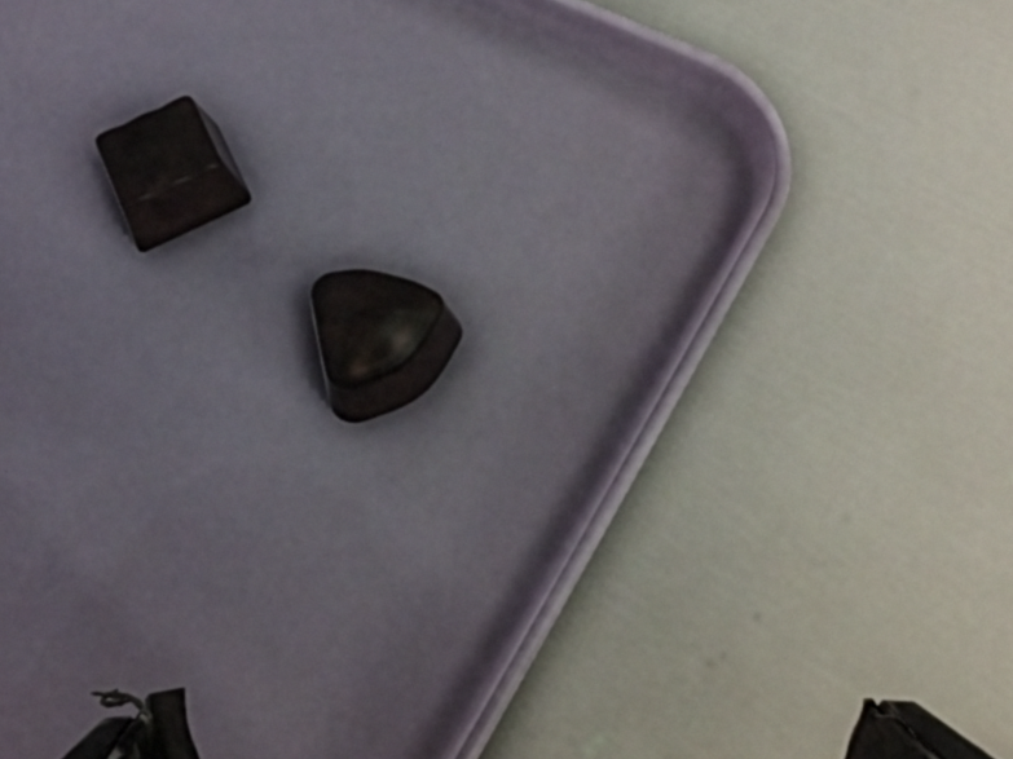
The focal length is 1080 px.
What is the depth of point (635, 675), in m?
0.194
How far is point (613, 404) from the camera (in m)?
0.213
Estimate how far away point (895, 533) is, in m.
0.199
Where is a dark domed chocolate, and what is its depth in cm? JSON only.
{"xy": [381, 371], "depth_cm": 20.6}
